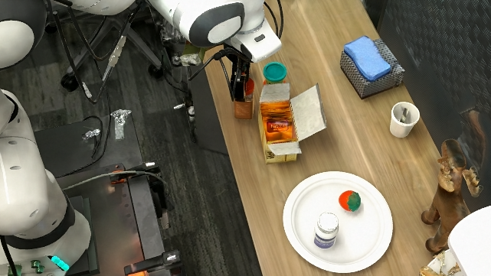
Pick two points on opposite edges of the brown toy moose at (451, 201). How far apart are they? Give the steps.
True size ≈ 19.3 cm
Opposite edges: (437, 251), (465, 157)
Apparent size = √((465 − 437)² + (251 − 157)²) = 98 px
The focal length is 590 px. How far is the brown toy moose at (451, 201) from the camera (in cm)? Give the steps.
Distance from the camera = focal length × true size / apparent size = 590 × 19.3 / 98 = 116.2 cm
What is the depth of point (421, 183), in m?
1.258
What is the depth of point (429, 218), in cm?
117.3
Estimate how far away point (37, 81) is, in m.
2.666
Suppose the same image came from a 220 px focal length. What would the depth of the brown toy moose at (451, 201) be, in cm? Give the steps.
Distance from the camera = focal length × true size / apparent size = 220 × 19.3 / 98 = 43.3 cm
